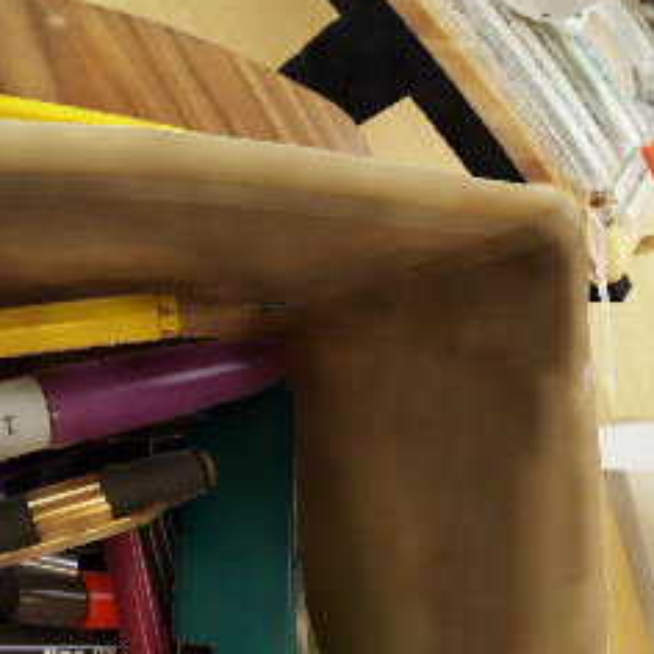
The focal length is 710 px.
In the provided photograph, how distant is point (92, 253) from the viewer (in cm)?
9.1

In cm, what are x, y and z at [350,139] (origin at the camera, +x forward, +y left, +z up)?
(20.7, -0.7, 5.5)

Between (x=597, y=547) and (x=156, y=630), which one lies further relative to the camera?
(x=156, y=630)

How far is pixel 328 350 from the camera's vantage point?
13.6 centimetres

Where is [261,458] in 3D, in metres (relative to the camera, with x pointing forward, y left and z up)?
(0.125, 0.012, -0.023)

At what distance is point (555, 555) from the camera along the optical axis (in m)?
0.088

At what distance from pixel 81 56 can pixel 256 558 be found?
0.432 feet

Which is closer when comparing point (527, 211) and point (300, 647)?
point (527, 211)

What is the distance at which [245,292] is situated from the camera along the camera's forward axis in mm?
122

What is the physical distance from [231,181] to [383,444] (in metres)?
0.069

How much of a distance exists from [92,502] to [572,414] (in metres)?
0.069

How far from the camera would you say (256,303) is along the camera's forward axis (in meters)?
0.110

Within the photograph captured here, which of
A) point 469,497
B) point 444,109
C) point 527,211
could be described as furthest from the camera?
point 444,109

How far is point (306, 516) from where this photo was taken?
145 mm

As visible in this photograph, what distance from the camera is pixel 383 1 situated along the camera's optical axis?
583 mm

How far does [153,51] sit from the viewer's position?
179 millimetres

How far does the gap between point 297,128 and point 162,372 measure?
10.7cm
